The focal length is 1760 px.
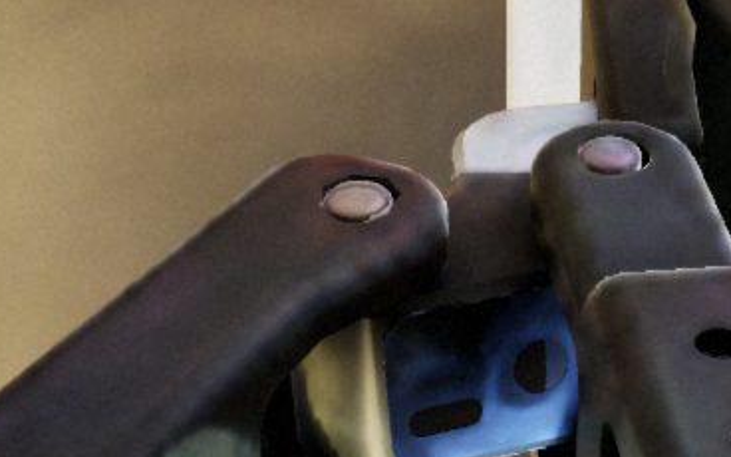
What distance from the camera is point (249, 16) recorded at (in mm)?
353

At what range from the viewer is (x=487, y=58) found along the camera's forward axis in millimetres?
339

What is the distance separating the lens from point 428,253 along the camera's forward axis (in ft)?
0.390

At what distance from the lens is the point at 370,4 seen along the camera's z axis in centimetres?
34.7

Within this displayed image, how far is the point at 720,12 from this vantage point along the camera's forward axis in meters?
0.152

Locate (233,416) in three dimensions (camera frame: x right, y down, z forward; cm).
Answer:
(-0.8, 1.1, 10.6)

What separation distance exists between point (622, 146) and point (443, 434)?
0.024 meters

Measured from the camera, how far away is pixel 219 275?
11.3 centimetres

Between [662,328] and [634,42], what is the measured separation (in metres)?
0.051

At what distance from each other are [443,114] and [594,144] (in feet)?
0.702

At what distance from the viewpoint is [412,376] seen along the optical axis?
0.399 feet

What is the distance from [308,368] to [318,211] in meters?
0.012

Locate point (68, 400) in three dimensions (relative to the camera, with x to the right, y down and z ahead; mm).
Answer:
(-17, 10, 102)

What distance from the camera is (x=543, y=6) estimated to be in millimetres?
331

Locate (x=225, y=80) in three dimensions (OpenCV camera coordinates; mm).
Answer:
(-28, -29, 352)

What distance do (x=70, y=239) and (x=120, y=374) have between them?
0.254 metres

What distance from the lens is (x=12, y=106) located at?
0.362m
